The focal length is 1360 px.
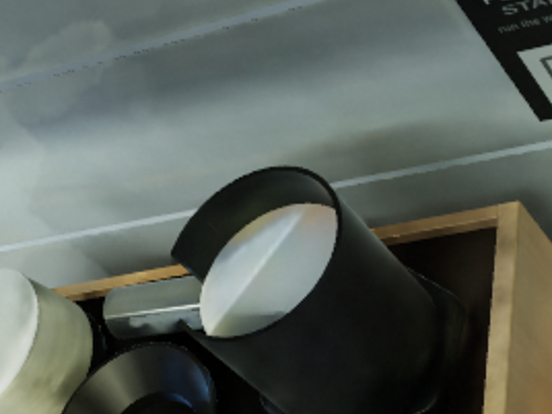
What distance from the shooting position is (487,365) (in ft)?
1.534

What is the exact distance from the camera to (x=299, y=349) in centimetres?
43.4

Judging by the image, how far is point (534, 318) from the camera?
1.612ft

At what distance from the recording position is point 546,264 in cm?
51.1

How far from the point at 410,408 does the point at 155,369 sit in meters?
0.116

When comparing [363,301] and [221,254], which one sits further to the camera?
[221,254]

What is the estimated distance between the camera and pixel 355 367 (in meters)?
0.449

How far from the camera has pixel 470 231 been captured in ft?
1.668

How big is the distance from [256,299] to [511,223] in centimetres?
10.1

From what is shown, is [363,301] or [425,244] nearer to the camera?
[363,301]

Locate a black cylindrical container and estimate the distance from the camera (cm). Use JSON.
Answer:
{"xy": [394, 369], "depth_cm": 46.0}

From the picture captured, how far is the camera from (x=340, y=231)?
16.94 inches

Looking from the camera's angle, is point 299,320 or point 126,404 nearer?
point 299,320

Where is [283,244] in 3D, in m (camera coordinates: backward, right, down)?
(-0.469, 0.002, 0.013)

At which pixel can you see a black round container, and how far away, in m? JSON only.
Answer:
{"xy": [126, 384], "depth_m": 0.544}

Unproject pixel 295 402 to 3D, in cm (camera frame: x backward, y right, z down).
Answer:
(-46.3, 0.7, 6.7)

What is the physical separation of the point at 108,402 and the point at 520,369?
6.71 inches

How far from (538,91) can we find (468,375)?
3.96 inches

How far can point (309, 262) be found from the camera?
1.500 ft
